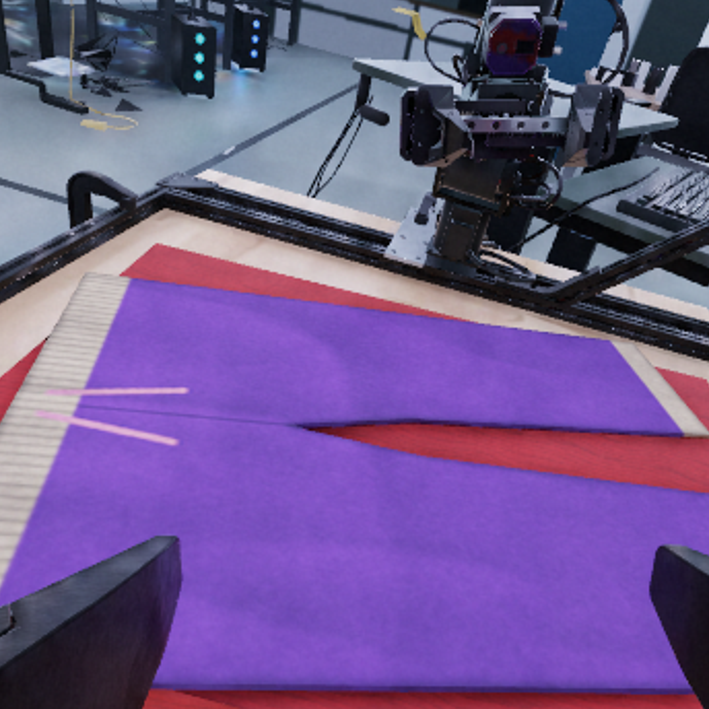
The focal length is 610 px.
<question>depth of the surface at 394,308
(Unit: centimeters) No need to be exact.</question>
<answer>Approximately 51 cm</answer>
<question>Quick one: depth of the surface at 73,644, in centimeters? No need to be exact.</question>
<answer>Approximately 7 cm</answer>
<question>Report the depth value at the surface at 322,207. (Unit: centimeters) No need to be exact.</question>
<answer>Approximately 91 cm</answer>
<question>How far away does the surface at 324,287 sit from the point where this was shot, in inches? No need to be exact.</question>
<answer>Approximately 20 in</answer>
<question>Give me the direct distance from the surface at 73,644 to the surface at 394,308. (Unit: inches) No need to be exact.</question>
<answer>Approximately 18 in</answer>
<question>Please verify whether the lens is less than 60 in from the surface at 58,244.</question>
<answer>Yes</answer>
